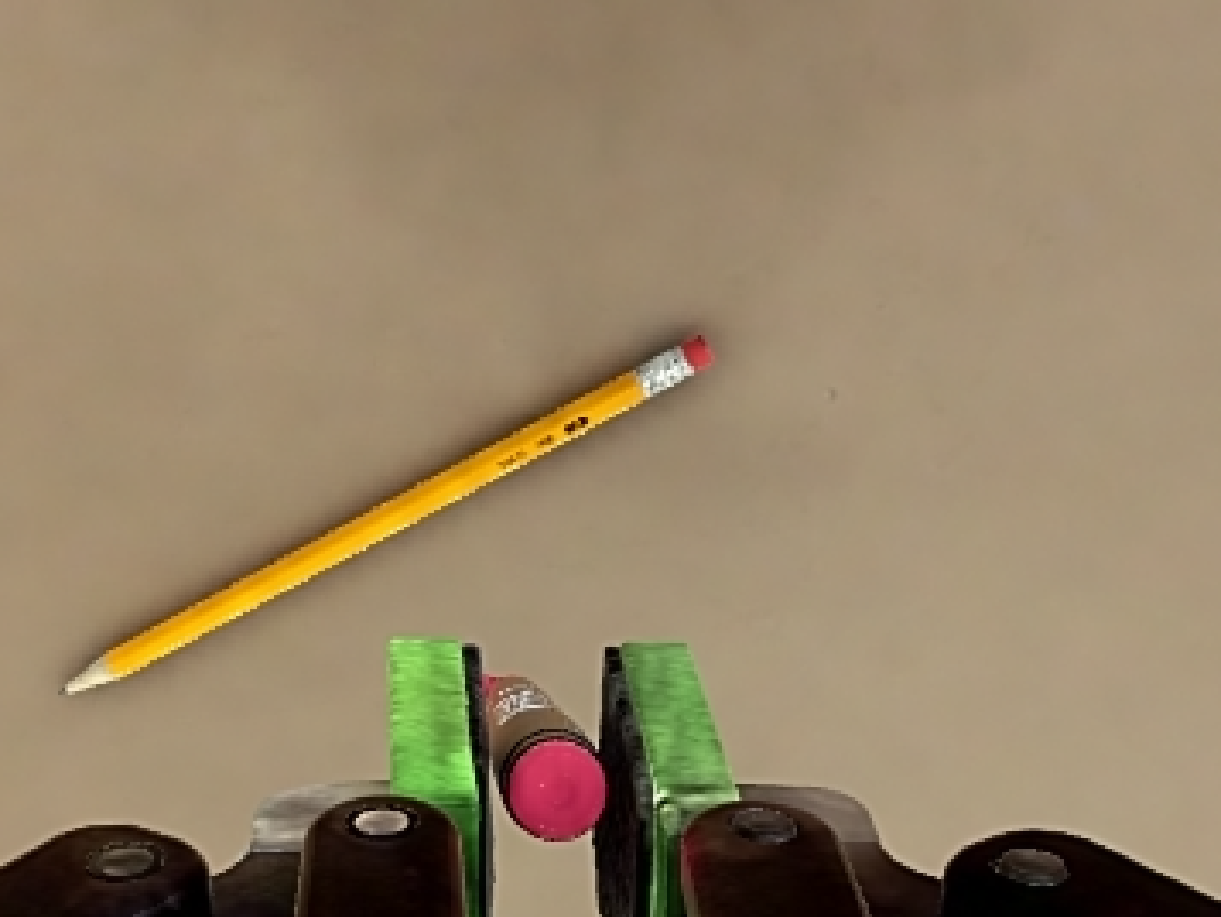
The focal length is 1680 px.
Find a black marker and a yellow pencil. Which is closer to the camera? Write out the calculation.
Black marker: at (569, 785), depth ≈ 14.4 cm
Yellow pencil: at (685, 354), depth ≈ 38.0 cm
Depths: 14.4 < 38.0
Closer to the camera: black marker
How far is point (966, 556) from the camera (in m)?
0.413
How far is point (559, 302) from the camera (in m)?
0.380
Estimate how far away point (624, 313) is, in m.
0.382
